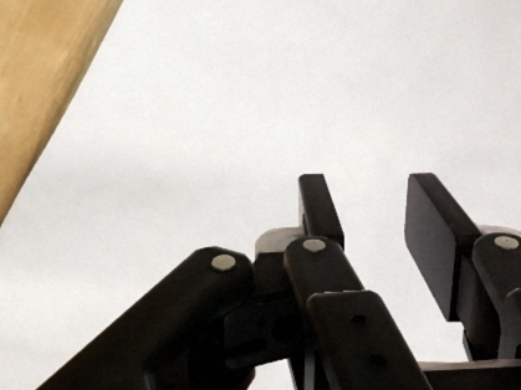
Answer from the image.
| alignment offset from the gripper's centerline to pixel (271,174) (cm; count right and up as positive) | (-2.1, -3.0) |
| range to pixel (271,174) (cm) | 26.2 |
